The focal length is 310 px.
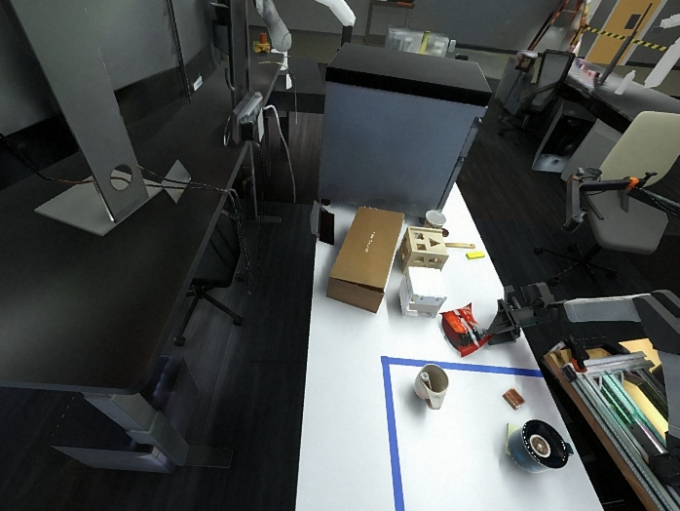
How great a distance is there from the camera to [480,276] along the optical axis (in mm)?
1327

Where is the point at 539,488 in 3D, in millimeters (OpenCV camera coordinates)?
(497, 590, 848)

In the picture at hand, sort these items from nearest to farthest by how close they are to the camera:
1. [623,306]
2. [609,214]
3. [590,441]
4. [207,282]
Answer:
[623,306] < [590,441] < [207,282] < [609,214]

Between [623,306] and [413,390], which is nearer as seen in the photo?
[623,306]

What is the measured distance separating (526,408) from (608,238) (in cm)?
148.3

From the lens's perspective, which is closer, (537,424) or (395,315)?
(537,424)

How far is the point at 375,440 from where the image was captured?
2.846 ft

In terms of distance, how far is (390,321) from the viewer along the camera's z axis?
112.7 cm

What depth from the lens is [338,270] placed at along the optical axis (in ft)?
3.56

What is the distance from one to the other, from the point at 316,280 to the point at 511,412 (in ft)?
2.42

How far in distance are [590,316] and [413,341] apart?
0.48 meters

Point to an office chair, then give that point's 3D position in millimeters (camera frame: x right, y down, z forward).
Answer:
(616,211), at (1774, -280, 2141)

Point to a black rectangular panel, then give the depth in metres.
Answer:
(321, 217), 1.419 metres

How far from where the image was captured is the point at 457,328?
3.516 feet

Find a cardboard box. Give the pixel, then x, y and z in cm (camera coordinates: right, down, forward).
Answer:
[367,283], at (8.4, 9.6, 104.2)

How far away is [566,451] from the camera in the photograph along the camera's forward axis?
32.07 inches

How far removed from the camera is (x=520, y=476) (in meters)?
0.86

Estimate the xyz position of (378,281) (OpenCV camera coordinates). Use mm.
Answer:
(120, 90, 1047)

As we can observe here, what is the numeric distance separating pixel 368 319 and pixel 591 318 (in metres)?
0.62

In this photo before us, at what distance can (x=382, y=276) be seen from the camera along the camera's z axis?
1.06 meters

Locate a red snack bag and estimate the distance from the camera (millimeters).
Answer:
(470, 334), 1052 millimeters
